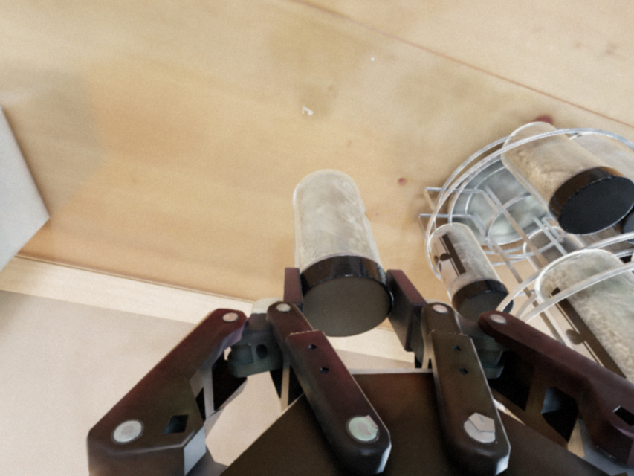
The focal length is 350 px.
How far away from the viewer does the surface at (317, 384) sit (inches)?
3.2 inches

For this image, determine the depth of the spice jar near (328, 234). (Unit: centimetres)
16.7 centimetres

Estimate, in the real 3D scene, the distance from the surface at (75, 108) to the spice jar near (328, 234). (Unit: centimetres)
25.1 centimetres

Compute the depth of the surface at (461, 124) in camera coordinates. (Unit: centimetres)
30.1 centimetres

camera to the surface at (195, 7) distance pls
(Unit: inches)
9.5 inches

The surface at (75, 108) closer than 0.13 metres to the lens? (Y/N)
N

